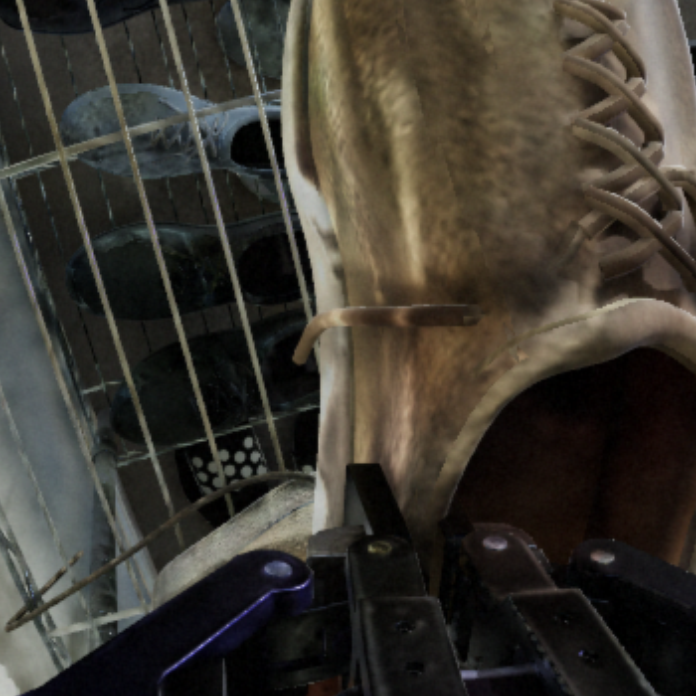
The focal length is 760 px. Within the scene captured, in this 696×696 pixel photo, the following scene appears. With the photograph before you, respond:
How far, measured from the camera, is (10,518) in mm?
481

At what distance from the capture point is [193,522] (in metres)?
1.002

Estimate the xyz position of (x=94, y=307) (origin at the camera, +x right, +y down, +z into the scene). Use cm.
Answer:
(-24.0, -4.3, 70.1)

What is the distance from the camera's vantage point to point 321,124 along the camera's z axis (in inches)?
6.72

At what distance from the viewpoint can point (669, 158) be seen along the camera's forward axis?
0.151 meters

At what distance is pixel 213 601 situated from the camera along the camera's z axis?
107 millimetres

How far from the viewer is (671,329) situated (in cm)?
12.8

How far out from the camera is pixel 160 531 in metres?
0.364

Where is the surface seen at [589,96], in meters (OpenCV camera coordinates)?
(0.047, -0.049, 0.137)

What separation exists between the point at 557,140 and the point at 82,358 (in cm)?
85.3

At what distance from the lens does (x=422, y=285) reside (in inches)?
5.74

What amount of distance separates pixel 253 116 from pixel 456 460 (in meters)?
0.580
